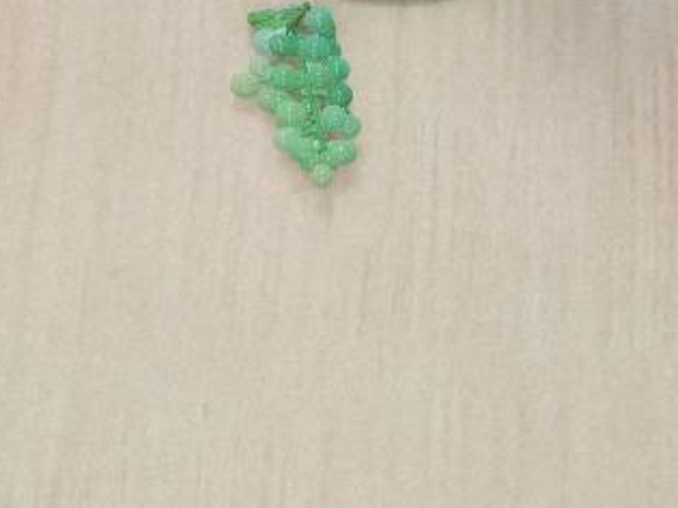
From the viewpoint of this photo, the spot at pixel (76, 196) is 1.53m away.
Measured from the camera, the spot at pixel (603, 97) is 1.56m away.
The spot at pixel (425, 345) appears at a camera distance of 1.49m.
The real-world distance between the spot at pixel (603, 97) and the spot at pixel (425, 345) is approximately 0.22m.
